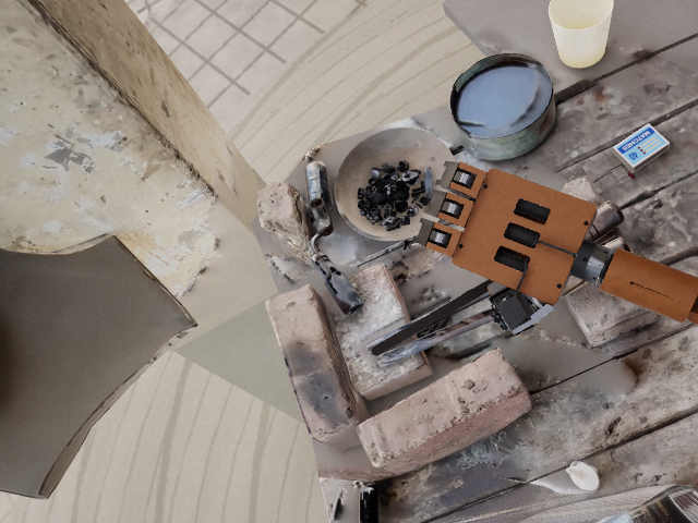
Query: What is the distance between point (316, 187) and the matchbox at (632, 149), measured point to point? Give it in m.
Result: approx. 0.494 m
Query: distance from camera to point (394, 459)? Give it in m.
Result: approx. 0.900 m
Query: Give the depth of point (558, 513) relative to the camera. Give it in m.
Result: approx. 0.872 m
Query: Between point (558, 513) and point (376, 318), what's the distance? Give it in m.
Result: approx. 0.355 m
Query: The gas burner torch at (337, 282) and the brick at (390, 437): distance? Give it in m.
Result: approx. 0.248 m
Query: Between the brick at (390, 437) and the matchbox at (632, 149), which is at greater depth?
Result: the matchbox
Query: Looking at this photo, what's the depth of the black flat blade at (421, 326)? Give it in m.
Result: approx. 0.984 m
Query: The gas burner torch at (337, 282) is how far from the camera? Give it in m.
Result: approx. 1.045 m
